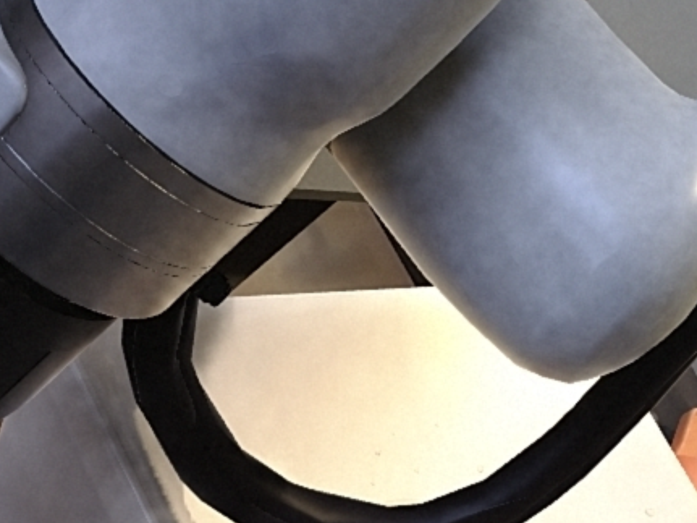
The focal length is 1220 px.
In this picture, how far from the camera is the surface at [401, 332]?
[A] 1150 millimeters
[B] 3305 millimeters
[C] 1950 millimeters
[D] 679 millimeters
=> [D] 679 millimeters
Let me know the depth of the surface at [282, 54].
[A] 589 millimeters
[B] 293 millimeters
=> [B] 293 millimeters
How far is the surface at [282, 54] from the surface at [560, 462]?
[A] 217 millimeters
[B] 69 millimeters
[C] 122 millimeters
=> [A] 217 millimeters
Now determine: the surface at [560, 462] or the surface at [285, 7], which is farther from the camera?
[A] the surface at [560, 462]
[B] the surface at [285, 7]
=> [A] the surface at [560, 462]
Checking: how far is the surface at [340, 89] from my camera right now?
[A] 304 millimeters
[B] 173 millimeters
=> [A] 304 millimeters
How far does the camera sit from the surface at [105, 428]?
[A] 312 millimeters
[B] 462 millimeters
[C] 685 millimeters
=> [B] 462 millimeters
